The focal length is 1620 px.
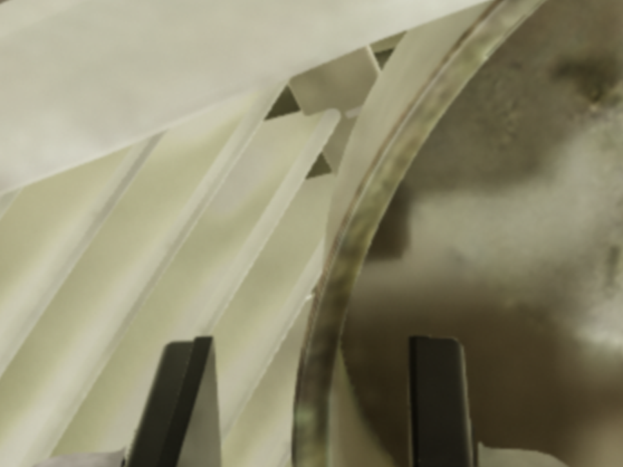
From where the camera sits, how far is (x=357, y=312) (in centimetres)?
26.4

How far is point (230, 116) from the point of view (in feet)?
0.915

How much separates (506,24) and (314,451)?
2.36 inches

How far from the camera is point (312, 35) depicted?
6.99 inches

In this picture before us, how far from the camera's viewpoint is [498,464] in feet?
0.617

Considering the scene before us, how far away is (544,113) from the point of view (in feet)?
0.840

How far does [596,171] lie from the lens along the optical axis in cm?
26.1

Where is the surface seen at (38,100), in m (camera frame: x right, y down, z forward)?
(-0.030, -0.015, 0.181)

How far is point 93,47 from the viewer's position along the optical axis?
0.582 ft

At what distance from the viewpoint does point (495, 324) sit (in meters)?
0.269

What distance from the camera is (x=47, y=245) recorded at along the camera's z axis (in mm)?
236

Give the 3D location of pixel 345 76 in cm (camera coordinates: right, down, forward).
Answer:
(0.6, -2.8, 29.5)

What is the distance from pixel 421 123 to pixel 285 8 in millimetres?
26

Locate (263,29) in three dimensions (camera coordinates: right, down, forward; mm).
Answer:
(-5, -22, 177)

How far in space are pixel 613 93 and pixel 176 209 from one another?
0.236 feet

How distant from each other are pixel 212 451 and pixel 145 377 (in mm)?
40
